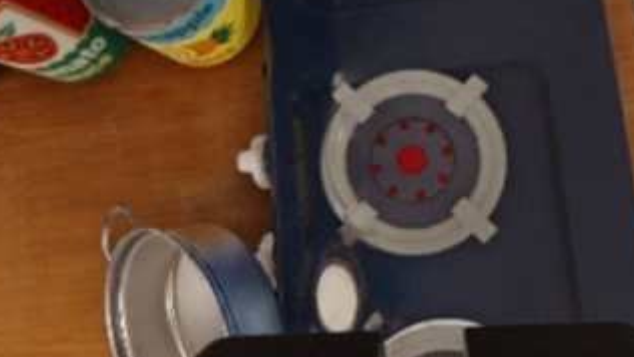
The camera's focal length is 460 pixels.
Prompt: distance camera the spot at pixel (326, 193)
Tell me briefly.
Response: 20.7 centimetres.

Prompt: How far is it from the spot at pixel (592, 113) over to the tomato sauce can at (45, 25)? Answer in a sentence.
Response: I get 25.5 centimetres.

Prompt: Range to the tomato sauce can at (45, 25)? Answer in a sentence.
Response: The depth is 24.7 centimetres.

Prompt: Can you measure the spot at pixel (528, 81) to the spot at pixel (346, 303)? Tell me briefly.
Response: Straight line: 12.4 centimetres.

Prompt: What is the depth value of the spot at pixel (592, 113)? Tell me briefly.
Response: About 17.4 centimetres from the camera.

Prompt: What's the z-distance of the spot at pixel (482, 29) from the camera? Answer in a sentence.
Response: The spot at pixel (482, 29) sits about 19.0 centimetres away.

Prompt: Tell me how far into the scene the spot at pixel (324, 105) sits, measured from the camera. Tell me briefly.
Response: 21.5 centimetres or so.

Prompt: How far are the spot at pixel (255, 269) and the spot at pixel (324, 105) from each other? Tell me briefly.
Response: Just about 7.7 centimetres.

